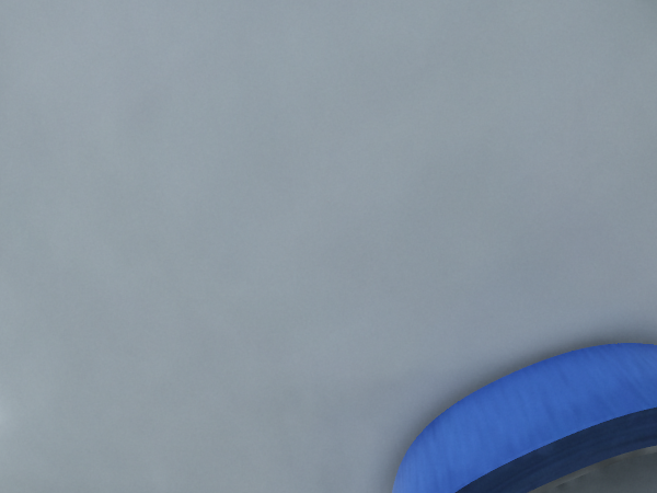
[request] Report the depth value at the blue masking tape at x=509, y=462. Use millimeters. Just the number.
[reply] 63
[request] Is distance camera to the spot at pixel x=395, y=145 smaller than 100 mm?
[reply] Yes
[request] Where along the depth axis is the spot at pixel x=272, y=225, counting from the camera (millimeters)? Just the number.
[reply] 85
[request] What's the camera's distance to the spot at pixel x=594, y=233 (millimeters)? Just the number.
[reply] 77
